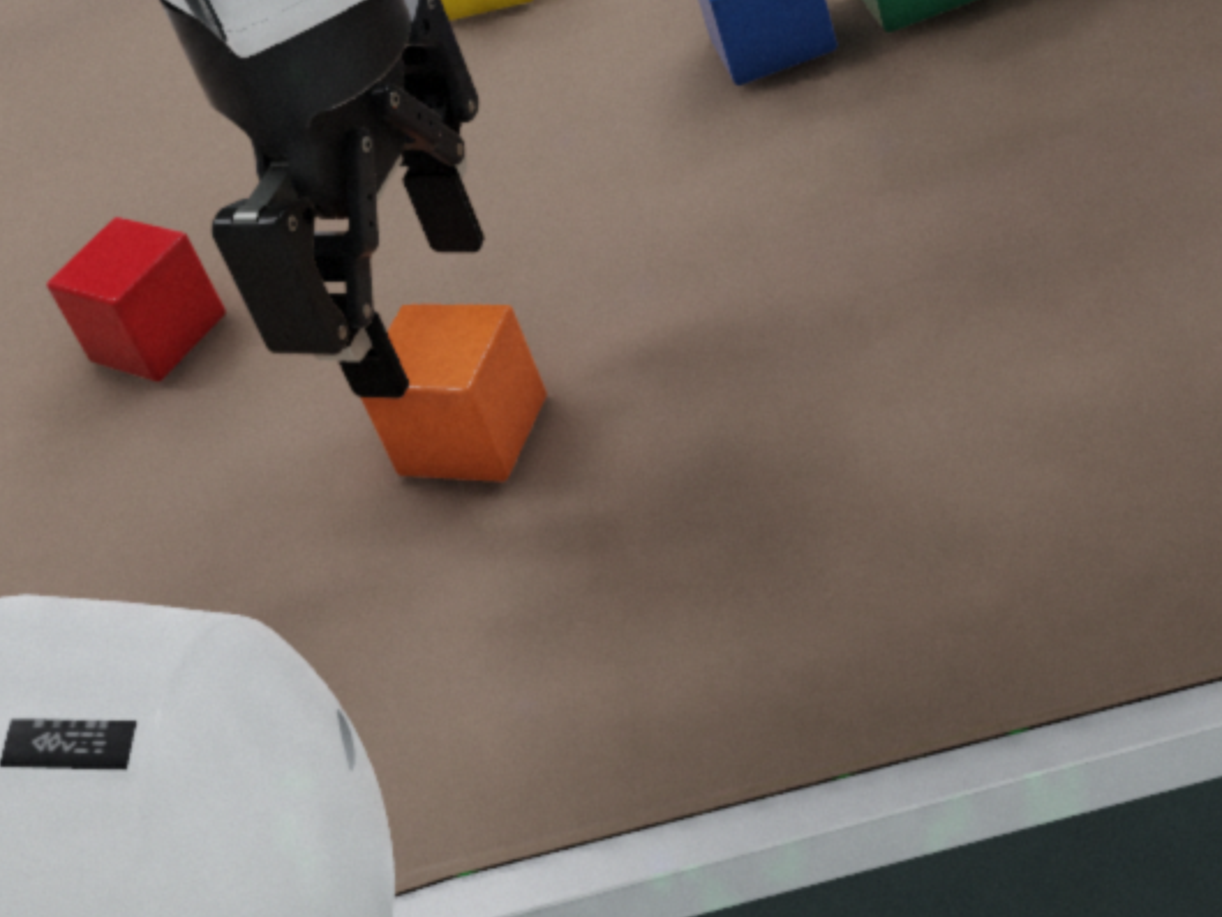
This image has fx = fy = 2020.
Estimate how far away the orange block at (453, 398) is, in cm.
77.5
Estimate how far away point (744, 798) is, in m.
0.620
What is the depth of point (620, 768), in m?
0.645
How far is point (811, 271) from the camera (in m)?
0.799
